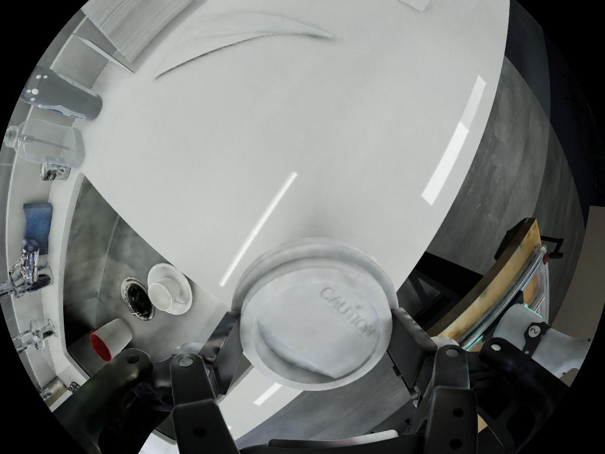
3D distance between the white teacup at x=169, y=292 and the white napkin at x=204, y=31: 17.7 in
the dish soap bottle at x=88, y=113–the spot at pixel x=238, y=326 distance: 14.7 in
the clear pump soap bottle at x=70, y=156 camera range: 6.8 in
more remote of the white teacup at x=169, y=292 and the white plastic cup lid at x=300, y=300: The white teacup
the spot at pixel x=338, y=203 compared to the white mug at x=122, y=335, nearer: The spot at pixel x=338, y=203
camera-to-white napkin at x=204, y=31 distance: 7.4 in
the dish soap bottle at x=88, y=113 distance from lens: 6.8 in
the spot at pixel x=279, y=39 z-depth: 7.8 in
